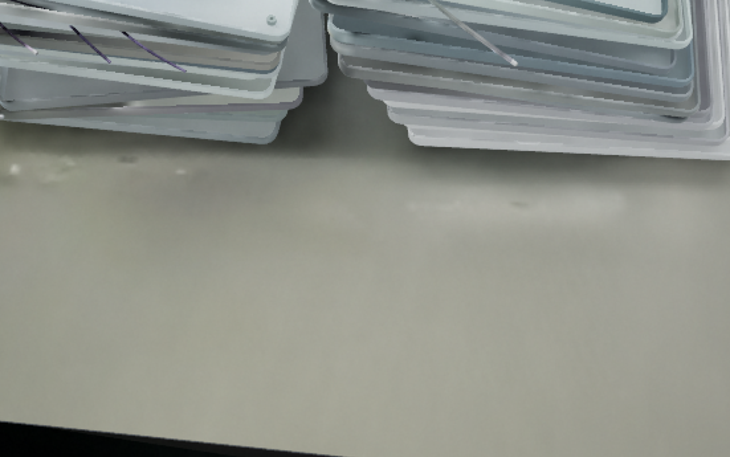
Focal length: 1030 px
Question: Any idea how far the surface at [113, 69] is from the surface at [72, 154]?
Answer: 56 millimetres.

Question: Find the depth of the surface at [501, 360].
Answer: 510 millimetres.

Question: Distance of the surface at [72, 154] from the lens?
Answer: 604 millimetres.

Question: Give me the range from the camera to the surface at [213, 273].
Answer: 553 millimetres.

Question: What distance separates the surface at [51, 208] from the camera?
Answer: 586 millimetres.

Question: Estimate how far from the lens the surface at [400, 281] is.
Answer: 539 millimetres.

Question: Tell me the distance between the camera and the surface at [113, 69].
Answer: 588 millimetres.

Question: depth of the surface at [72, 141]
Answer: 609 millimetres.

